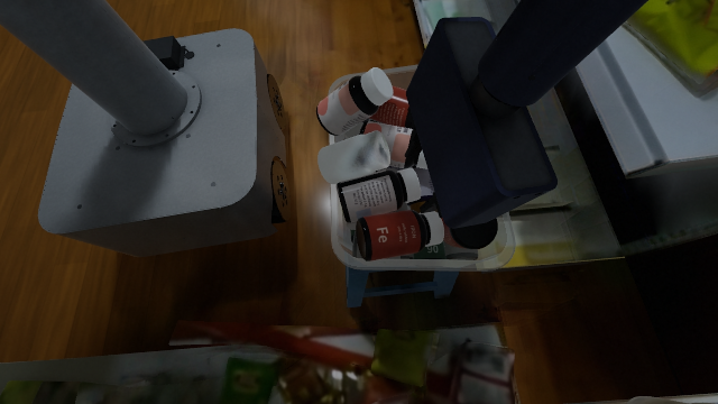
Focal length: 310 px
Prompt: Estimate the real-world distance between the plastic bin at pixel (506, 245) and the yellow green snack pack at pixel (390, 349). Give it in mm. Number only.
Response: 400

Prompt: What's the z-distance of the yellow green snack pack at pixel (390, 349) from the camera (mm)? Number only.
Response: 679

Prompt: Judging by depth only, is pixel (618, 12) nearer to the viewer than the pale label bottle at pixel (374, 202)? Write 1 for yes and 0 for no.
Response: 1

Prompt: farther from camera: the long red white package at pixel (301, 339) or the plastic bin at pixel (506, 245)?
Response: long red white package

Prompt: Using depth, how far is the pale label bottle at pixel (374, 202) from the long red white package at pixel (301, 339) (mm)? Number only.
Response: 463

Prompt: In the actual world, pixel (618, 12) is how far from pixel (489, 202) (mm)? Number only.
Response: 116

